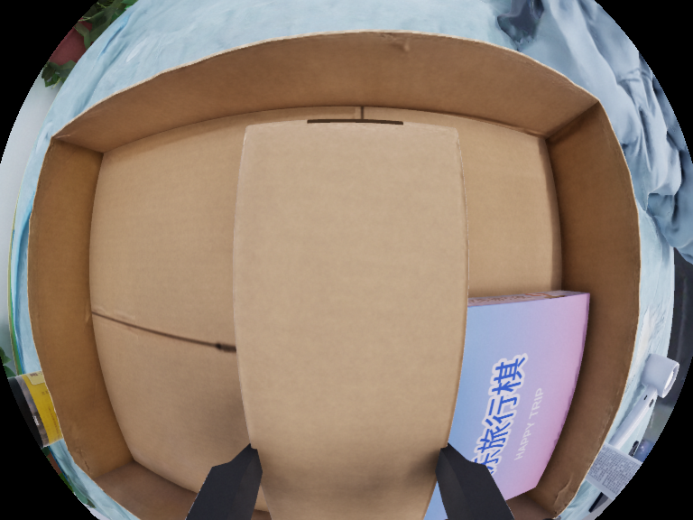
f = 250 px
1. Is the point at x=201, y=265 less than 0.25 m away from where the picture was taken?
Yes.
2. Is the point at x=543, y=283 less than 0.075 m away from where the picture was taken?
No.
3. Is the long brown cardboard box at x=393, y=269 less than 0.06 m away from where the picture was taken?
No.
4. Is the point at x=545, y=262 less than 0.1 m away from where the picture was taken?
No.
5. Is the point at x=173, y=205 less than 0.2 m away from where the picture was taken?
Yes.
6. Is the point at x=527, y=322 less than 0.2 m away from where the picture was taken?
Yes.
